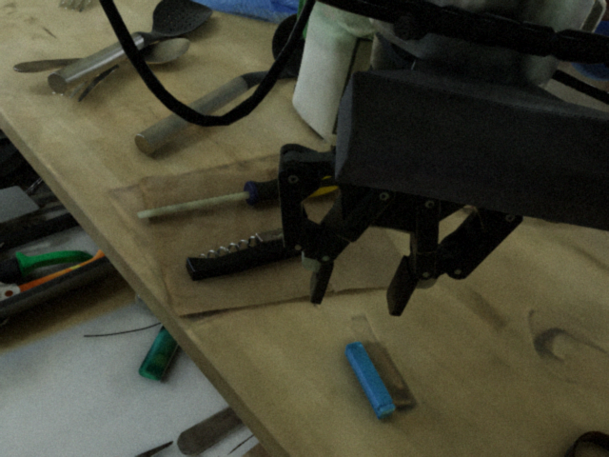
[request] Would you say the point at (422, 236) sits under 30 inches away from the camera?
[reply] yes
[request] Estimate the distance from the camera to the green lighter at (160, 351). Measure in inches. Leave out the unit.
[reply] 23
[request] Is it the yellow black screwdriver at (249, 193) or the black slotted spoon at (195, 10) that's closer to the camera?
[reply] yellow black screwdriver
